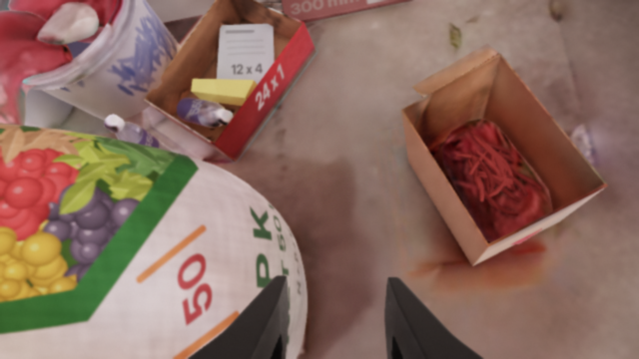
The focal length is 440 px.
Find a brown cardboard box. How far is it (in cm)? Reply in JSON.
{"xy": [467, 91], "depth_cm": 72.8}
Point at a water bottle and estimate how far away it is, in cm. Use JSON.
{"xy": [196, 110], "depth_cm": 92.9}
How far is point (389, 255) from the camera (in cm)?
85.0
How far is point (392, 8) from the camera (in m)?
1.015
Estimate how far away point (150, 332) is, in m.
0.395
